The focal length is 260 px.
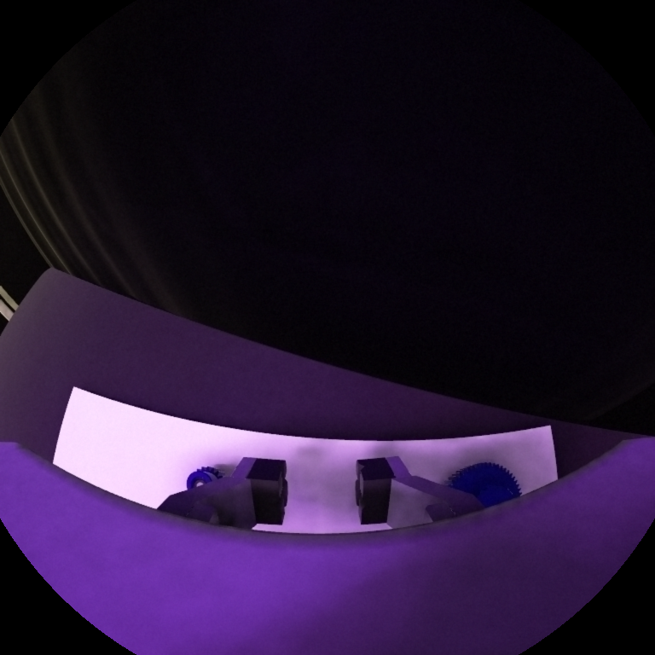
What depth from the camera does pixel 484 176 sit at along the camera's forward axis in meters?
0.318

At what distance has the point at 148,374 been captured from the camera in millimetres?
163

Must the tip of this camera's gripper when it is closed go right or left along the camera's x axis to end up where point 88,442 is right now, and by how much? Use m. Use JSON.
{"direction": "left", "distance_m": 0.174}

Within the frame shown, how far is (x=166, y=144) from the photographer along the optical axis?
40.1 cm

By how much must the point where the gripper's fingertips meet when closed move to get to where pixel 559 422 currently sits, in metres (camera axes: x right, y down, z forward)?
(0.190, 0.024, 0.060)

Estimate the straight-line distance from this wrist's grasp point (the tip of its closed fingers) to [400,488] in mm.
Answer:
32

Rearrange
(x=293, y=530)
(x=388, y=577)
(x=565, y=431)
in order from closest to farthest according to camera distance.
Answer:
(x=388, y=577), (x=293, y=530), (x=565, y=431)

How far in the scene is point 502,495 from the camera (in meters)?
0.098

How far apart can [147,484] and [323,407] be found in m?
0.126

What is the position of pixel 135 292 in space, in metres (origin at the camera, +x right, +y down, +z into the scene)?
(-0.990, -0.178, 1.084)

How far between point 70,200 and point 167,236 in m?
0.678

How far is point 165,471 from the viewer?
0.121 m

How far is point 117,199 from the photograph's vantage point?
566mm

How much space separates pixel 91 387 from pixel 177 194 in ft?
1.826

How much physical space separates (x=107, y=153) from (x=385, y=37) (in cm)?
72.8

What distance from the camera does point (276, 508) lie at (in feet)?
0.209

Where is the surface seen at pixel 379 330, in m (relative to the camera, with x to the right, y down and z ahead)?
(0.150, 0.009, 0.735)

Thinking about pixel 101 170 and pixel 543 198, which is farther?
pixel 101 170

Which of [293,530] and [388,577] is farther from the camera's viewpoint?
[293,530]

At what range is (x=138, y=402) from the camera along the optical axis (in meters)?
0.150

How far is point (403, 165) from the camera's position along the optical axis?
0.354m

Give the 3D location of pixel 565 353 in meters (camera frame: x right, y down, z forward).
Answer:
(0.695, 0.076, 0.535)

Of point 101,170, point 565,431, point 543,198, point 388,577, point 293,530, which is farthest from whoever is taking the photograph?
point 101,170

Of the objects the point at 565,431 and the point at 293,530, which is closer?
the point at 293,530

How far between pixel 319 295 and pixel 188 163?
46.2 centimetres

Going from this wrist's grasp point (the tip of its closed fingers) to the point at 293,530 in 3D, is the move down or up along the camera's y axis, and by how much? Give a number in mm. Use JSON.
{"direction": "down", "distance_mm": 55}

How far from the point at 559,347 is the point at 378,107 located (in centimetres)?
73.8
